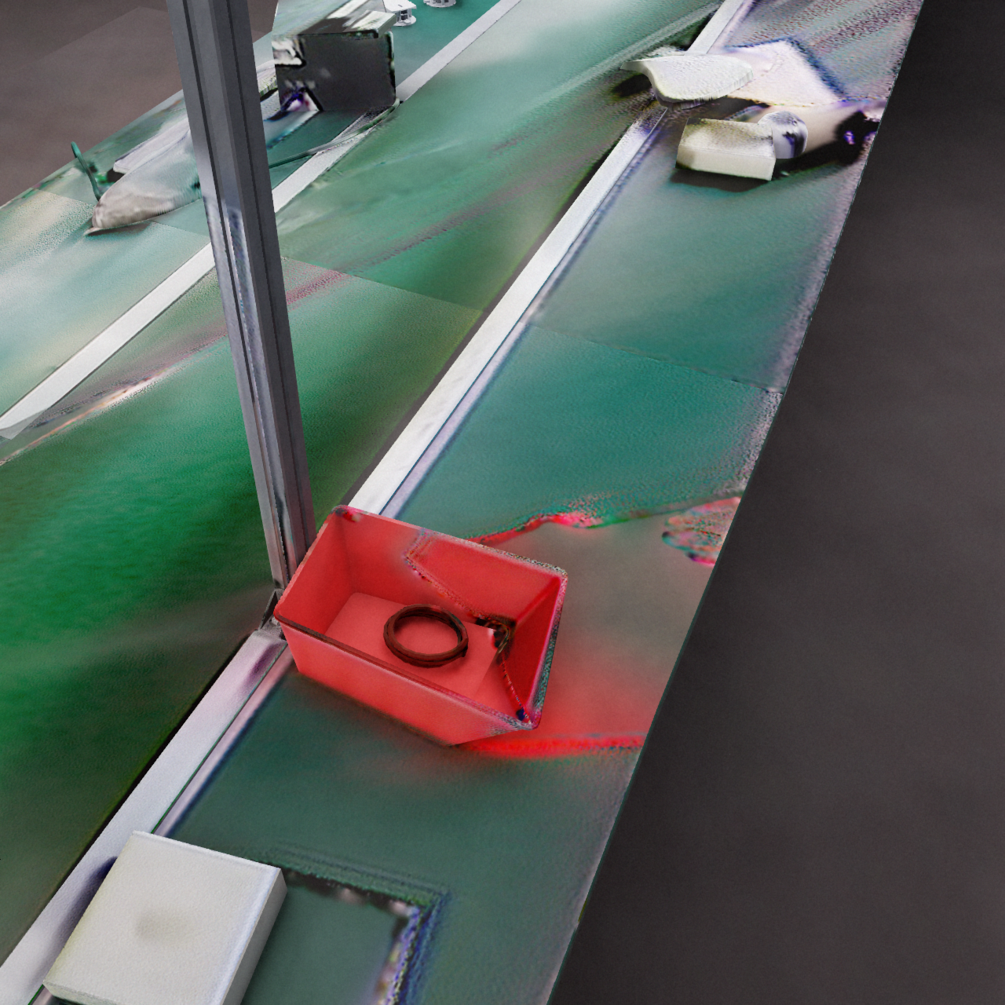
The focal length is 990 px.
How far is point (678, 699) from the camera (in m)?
1.808
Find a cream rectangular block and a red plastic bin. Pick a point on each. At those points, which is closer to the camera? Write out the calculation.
Cream rectangular block: pixel (126, 941), depth ≈ 72.2 cm
Red plastic bin: pixel (422, 644), depth ≈ 96.0 cm
Comparison: 72.2 < 96.0
Closer: cream rectangular block
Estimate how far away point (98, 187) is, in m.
1.547
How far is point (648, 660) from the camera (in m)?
0.958
